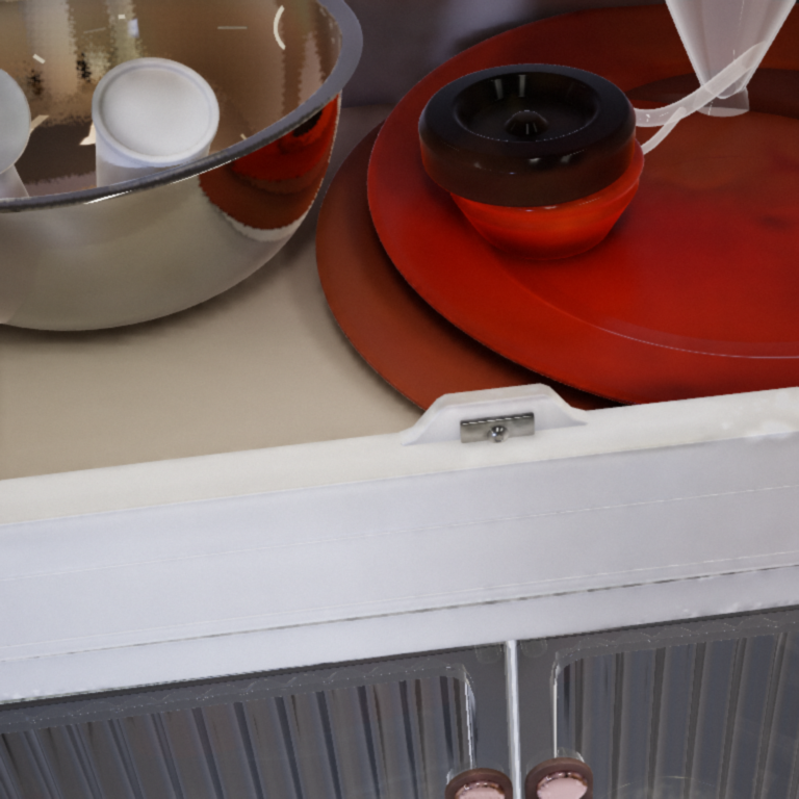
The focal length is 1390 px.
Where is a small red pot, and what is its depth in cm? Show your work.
Location: (576, 223)
Edges: (480, 233), (637, 187)
Size in pixels = sqrt((637 - 480)^2 + (233 - 187)^2) = 164 px
Real size ≈ 5.4 cm
Distance from the camera = focal length * real size / size in pixels = 1390 * 5.4 / 164 = 45.8 cm
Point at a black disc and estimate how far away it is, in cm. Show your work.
Location: (577, 150)
Edges: (419, 135), (635, 135)
Size in pixels = 635 - 419 = 216 px
Real size ≈ 6.9 cm
Distance from the camera = focal length * real size / size in pixels = 1390 * 6.9 / 216 = 44.4 cm
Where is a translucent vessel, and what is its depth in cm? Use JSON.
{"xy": [714, 27], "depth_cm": 50.4}
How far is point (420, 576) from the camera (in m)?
0.355
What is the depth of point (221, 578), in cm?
34.9
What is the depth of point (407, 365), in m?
0.419
